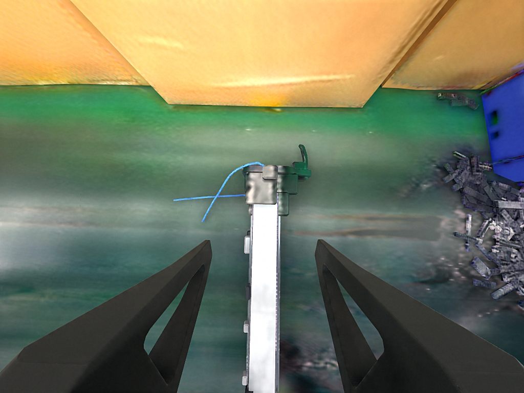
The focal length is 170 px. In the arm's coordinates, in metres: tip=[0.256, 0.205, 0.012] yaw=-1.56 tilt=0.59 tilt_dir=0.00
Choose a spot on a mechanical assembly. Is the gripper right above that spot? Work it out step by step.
Mechanical assembly: at (265, 225)
Spot straight below the gripper: (262, 234)
Offset right in the picture: about 0.003 m
Offset up in the picture: about 0.010 m
Picture right, in the arm's axes = (cos(yaw), sin(yaw)) = (cos(-1.56), sin(-1.56)) = (0.011, -1.000)
Picture up, in the arm's axes = (-sin(yaw), cos(yaw)) = (1.000, 0.011)
Move = offset right * picture right + offset up * picture up = 0.003 * (0.011, -1.000) + 0.010 * (1.000, 0.011) = (0.010, -0.003) m
New position = tip + move = (0.256, 0.205) + (0.010, -0.003) = (0.266, 0.202) m
Length of the move = sqrt(0.010^2 + (-0.003)^2) = 0.010 m
Lined up (within 0.02 m)? 0.010 < 0.02, so yes
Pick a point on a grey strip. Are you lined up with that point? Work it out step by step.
Grey strip: at (512, 205)
Spot straight below the gripper: (262, 234)
Offset right in the picture: about 0.326 m
Offset up in the picture: about 0.042 m
Picture right, in the arm's axes = (cos(yaw), sin(yaw)) = (cos(-1.56), sin(-1.56)) = (0.011, -1.000)
Picture up, in the arm's axes = (-sin(yaw), cos(yaw)) = (1.000, 0.011)
Move = offset right * picture right + offset up * picture up = 0.326 * (0.011, -1.000) + 0.042 * (1.000, 0.011) = (0.046, -0.326) m
New position = tip + move = (0.256, 0.205) + (0.046, -0.326) = (0.302, -0.121) m
Length of the move = sqrt(0.046^2 + (-0.326)^2) = 0.329 m
Lined up (within 0.02 m)? 0.329 >= 0.02, so no
